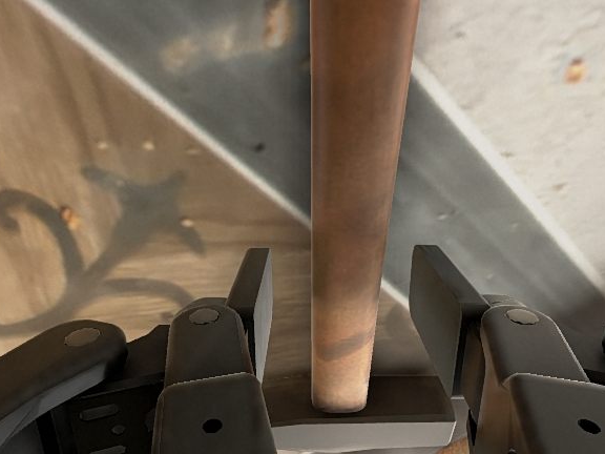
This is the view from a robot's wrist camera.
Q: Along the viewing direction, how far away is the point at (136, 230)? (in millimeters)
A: 128 mm
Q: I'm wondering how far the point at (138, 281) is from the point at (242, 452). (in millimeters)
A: 110 mm
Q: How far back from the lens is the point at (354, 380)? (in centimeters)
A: 13.7 cm
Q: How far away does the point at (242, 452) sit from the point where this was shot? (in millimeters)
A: 40 mm
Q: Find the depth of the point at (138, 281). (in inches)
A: 5.4 in
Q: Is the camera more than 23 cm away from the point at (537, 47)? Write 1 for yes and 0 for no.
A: 0
